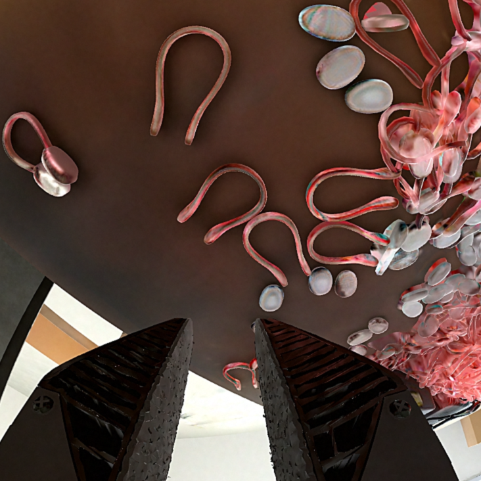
Q1. Is the bundled black cord seen at (465,411) less than 60 centimetres from the gripper's fingertips? (Y/N)
A1. Y.

Q2. Is the spot at pixel (1,278) less than 90 centimetres from the gripper's fingertips? (Y/N)
A2. Y.

Q3. Is the spot at pixel (303,257) less than 2 centimetres from the gripper's fingertips? (Y/N)
A3. N.

